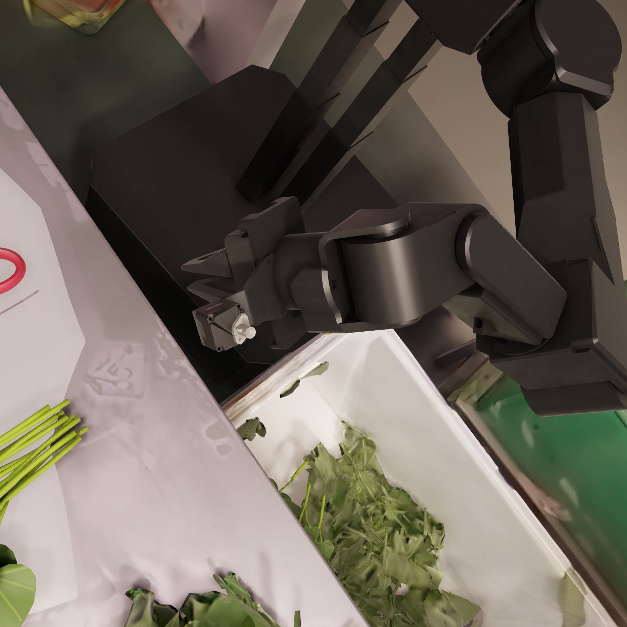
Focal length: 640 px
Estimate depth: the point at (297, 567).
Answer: 645 mm.
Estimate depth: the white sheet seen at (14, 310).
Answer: 604 mm.
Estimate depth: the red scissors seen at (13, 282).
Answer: 598 mm.
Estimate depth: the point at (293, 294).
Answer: 446 mm.
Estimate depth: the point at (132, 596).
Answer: 558 mm.
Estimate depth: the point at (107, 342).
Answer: 640 mm.
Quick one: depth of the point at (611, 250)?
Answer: 659 mm.
